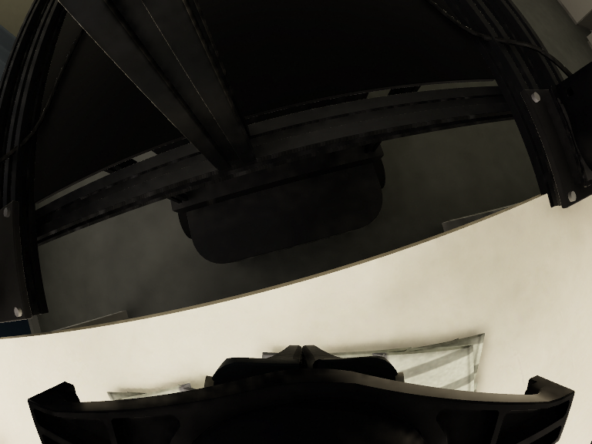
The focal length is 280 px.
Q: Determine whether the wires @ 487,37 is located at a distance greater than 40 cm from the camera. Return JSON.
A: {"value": false}
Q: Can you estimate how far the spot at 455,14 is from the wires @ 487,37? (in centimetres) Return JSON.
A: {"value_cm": 5.9}
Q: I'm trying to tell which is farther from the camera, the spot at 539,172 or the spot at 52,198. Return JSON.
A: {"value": "spot at 52,198"}
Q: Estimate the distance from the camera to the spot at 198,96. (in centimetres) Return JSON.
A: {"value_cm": 11.2}
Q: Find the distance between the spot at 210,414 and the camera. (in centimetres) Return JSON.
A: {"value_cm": 4.2}
